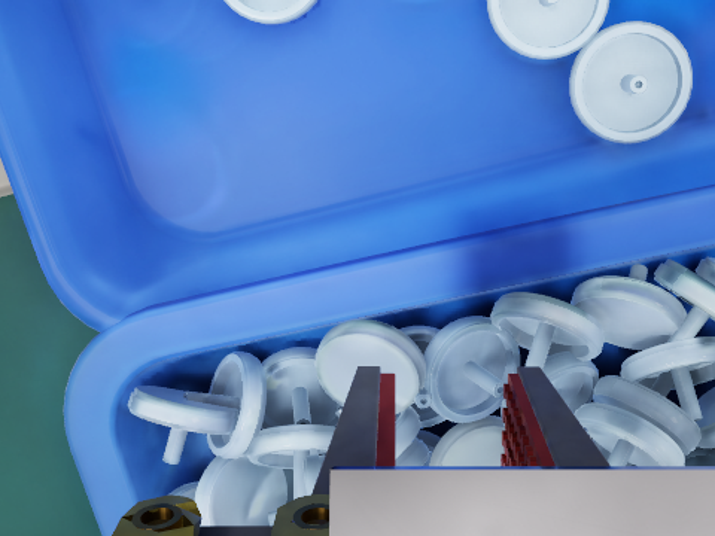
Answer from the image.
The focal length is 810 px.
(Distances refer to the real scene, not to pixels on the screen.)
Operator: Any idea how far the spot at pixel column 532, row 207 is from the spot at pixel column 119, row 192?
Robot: 12.0cm.
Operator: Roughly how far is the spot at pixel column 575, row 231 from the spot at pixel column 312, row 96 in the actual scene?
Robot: 8.3cm.
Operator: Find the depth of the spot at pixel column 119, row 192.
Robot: 24.1cm.
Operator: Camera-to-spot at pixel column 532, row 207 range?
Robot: 21.4cm.
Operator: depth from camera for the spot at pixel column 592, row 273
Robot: 23.2cm.
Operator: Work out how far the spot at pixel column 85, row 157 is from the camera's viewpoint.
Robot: 23.4cm.
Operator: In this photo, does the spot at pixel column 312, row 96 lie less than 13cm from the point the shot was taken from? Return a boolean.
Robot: False
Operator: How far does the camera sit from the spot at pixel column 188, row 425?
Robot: 22.5cm.
